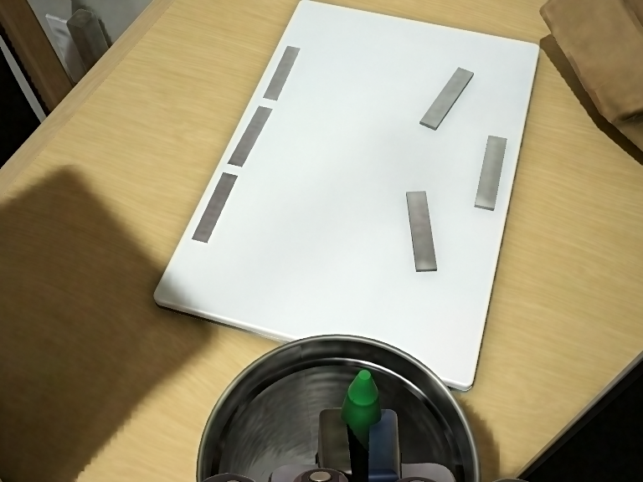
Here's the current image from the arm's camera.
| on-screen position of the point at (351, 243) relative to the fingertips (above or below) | above |
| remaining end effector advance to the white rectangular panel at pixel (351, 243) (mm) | 260 |
